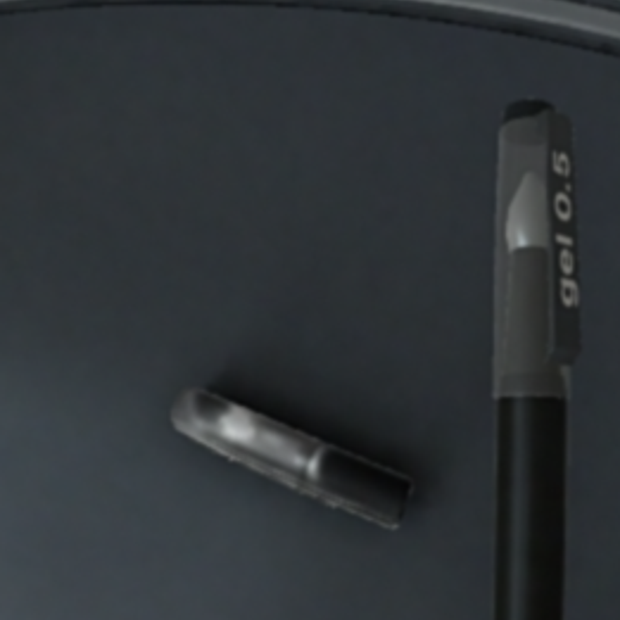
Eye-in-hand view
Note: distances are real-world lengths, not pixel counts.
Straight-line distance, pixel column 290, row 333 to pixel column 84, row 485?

approximately 2.6 inches

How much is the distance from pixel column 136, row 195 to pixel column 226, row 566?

approximately 3.9 inches

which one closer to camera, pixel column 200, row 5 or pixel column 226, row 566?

pixel column 226, row 566

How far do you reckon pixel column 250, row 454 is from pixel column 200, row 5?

approximately 5.2 inches

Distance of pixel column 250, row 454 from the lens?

approximately 5.4 inches

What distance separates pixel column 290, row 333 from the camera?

approximately 6.0 inches

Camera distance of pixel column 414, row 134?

approximately 6.1 inches

